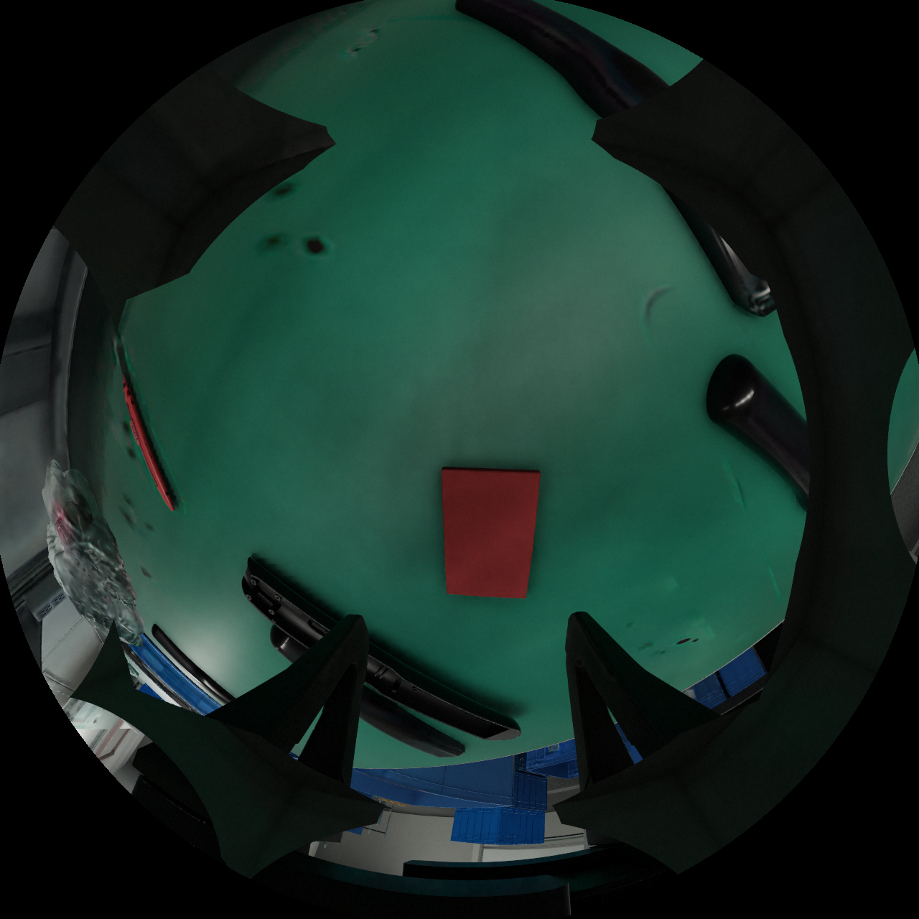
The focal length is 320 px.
* **forward end effector travel left to the black handle @ <787, 448>:** 2.4 centimetres
* **tool tip to the spot at pixel <445, 216>:** 14.7 centimetres
* **vertical aim offset for the black handle @ <787, 448>, gripper frame:** up by 5.5 centimetres
* **lateral move to align with the spot at pixel <385, 423>:** left by 3.4 centimetres
